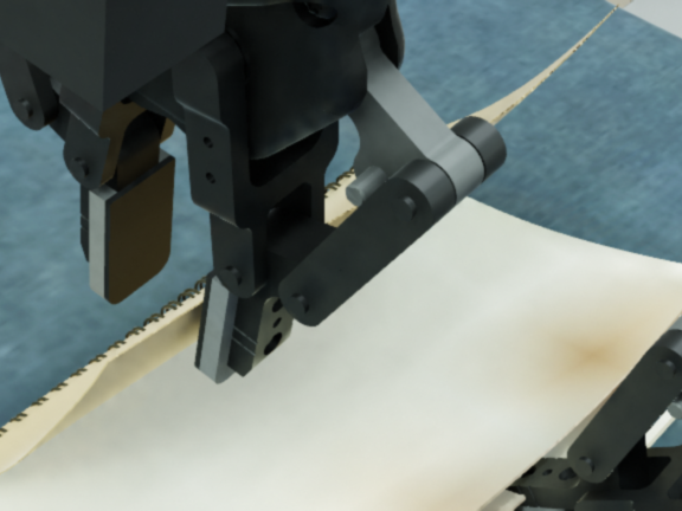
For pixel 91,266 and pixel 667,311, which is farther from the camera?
Pixel 667,311 is deeper.
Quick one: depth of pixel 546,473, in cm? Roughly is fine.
Somewhere near 43 cm.
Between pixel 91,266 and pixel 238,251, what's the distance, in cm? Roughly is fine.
It's about 6 cm.
